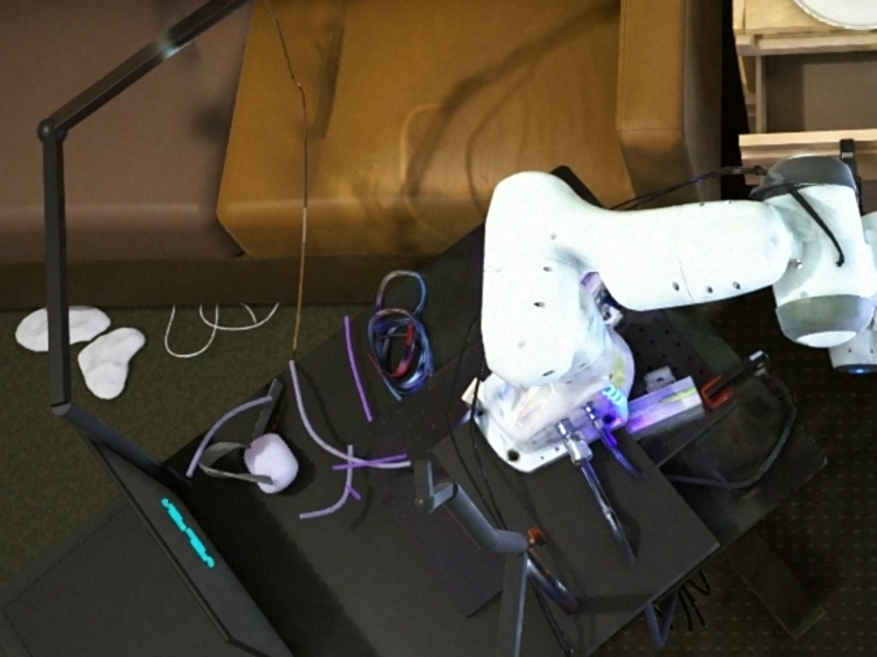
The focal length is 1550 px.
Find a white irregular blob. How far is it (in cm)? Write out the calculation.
Location: (115, 357)
Edge pixels: (92, 391), (121, 328)
Size in pixels = √((121 - 92)² + (391 - 328)²) = 69 px
Physical size ≈ 13.8 cm
Distance = focal length · physical size / size in pixels = 1550 · 13.8 / 69 = 310.0 cm
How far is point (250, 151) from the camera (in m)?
2.730
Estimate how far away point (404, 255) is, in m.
2.801
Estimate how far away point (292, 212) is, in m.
2.675
